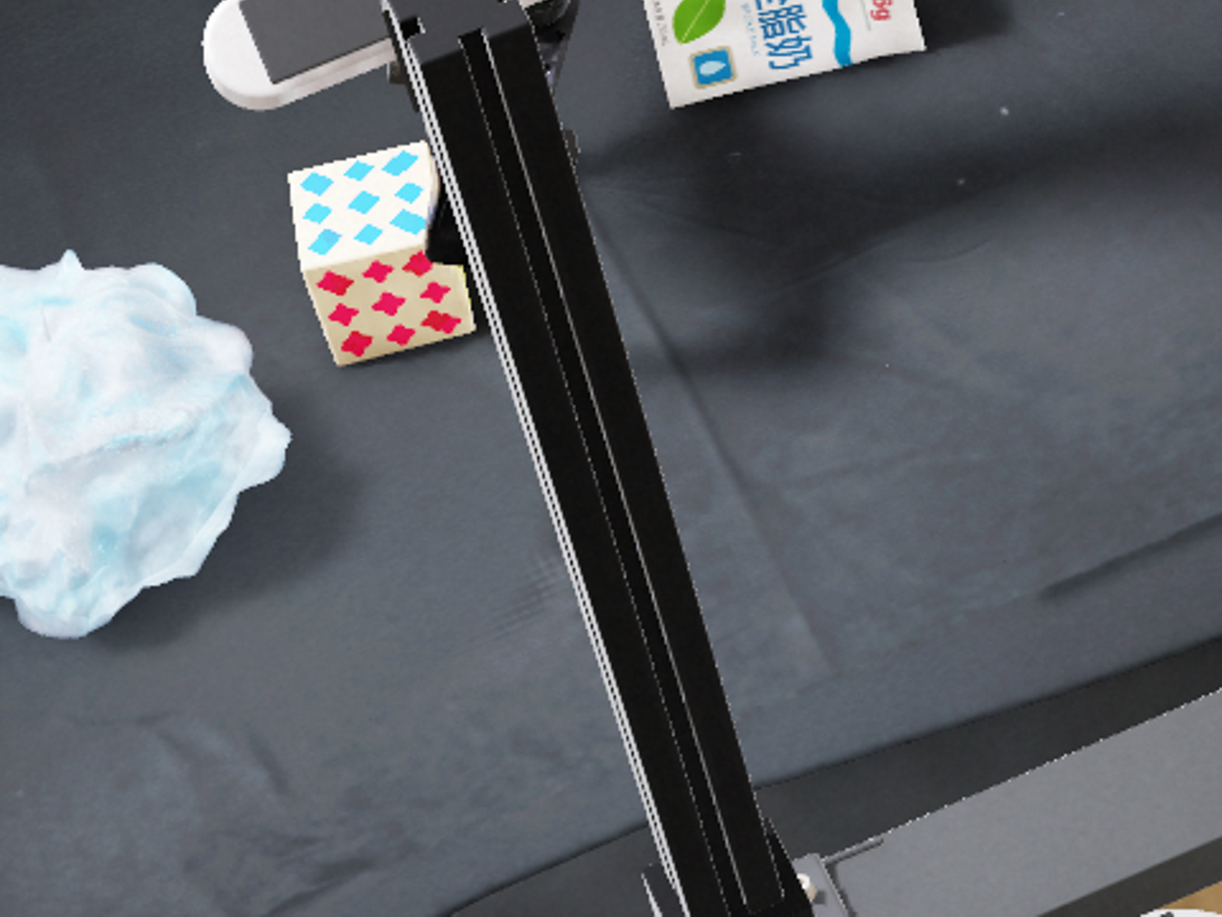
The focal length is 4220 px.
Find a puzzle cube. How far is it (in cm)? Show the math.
Position in the image: (355, 222)
Endpoints: (354, 158), (402, 349)
Apparent size = √((402 - 354)² + (349 - 158)²) = 197 px
True size ≈ 7.7 cm
Depth = focal length · true size / apparent size = 4220 · 7.7 / 197 = 164.9 cm
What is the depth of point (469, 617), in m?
1.557
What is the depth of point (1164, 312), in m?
1.605
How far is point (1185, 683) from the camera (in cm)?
151.0
